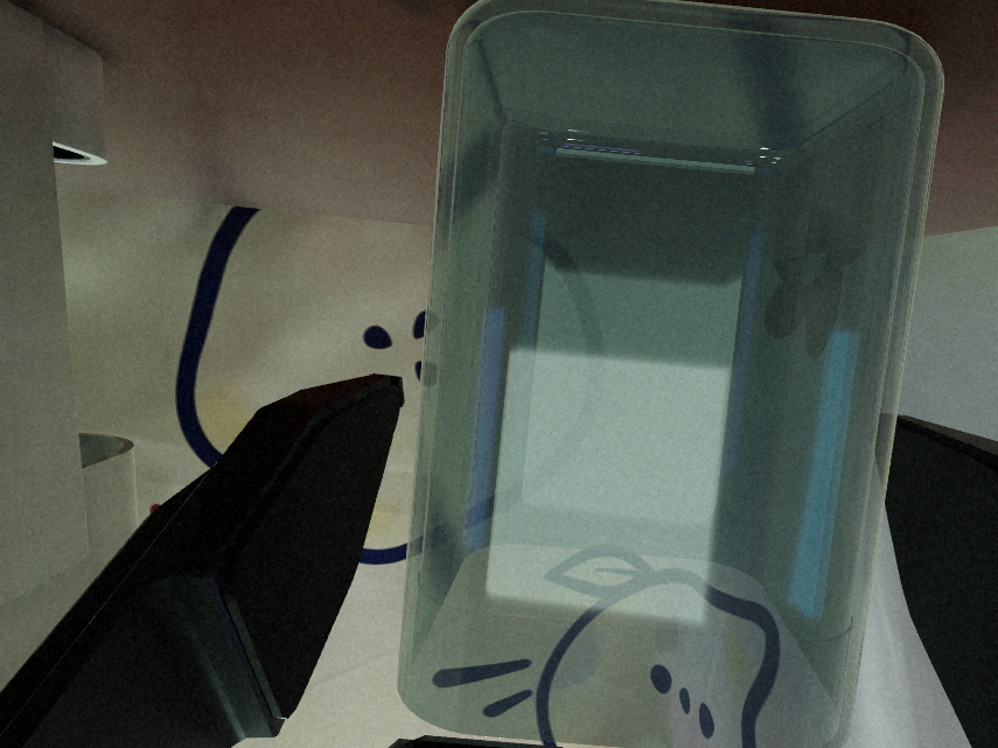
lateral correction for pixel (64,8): left
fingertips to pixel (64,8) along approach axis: 2.6 centimetres
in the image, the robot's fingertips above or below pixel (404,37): below
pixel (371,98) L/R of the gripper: left
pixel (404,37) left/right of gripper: left
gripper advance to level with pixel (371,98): 5.7 centimetres
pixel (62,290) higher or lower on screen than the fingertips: higher
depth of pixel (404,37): 9.9 centimetres
